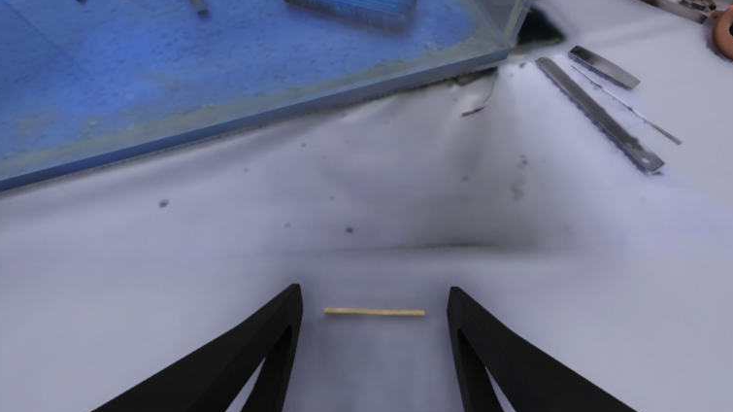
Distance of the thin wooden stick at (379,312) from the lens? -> Somewhere near 120 millimeters.
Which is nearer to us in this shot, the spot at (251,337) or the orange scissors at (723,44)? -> That's the spot at (251,337).
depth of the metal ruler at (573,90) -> The metal ruler at (573,90) sits about 157 millimeters away.
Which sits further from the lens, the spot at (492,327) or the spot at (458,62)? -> the spot at (458,62)
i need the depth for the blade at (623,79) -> 158 millimeters, roughly.
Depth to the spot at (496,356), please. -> 70 millimeters from the camera.
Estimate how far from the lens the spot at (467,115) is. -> Roughly 156 millimeters.
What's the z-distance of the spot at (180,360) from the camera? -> 63 millimeters or so.
